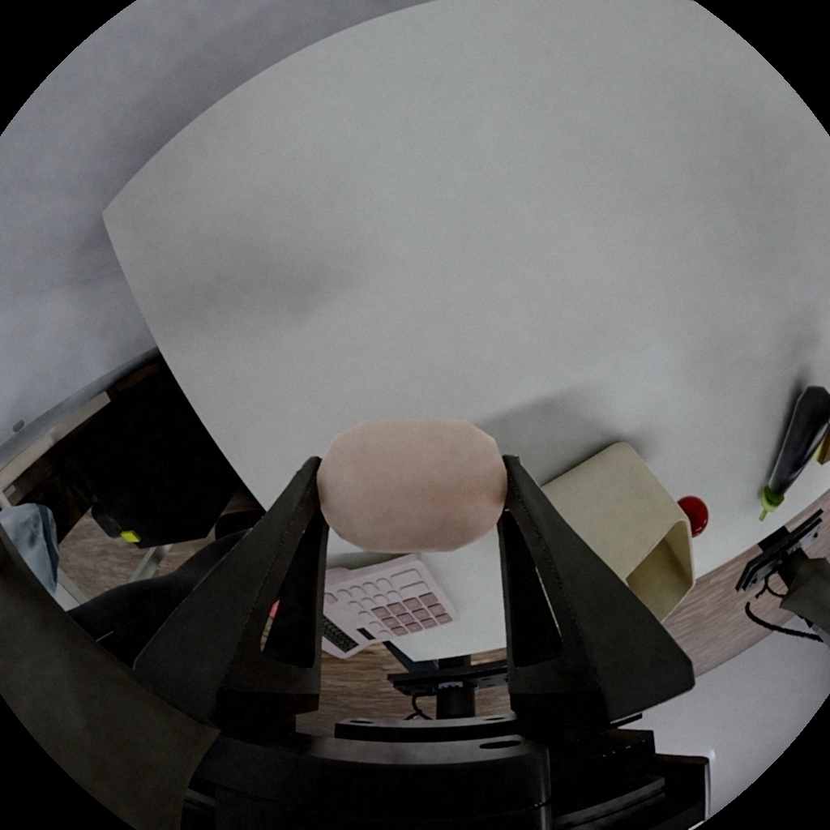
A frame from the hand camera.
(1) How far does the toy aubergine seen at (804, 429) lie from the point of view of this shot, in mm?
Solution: 173 mm
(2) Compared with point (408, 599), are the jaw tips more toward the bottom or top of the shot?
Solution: top
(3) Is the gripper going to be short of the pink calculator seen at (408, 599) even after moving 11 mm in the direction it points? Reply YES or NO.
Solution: YES
